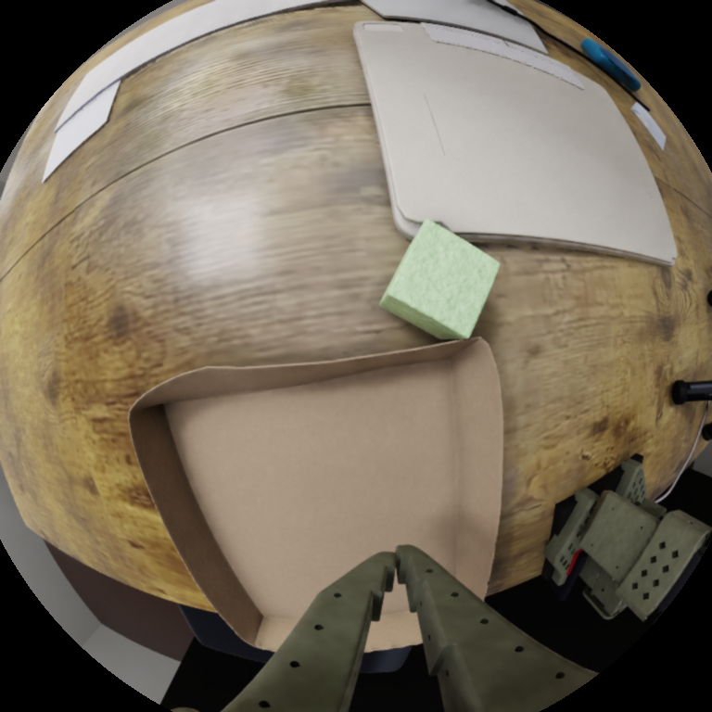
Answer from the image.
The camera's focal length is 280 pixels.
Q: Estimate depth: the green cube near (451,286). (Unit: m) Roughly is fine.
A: 0.09 meters.
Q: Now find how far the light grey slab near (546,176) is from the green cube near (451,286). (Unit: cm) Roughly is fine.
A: Roughly 11 centimeters in a straight line.
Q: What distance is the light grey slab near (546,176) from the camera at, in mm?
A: That's 110 millimeters.
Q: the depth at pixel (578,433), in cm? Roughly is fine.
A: About 13 centimeters.
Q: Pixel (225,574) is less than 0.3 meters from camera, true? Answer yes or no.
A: Yes
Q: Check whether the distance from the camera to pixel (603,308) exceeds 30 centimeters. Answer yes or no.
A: No
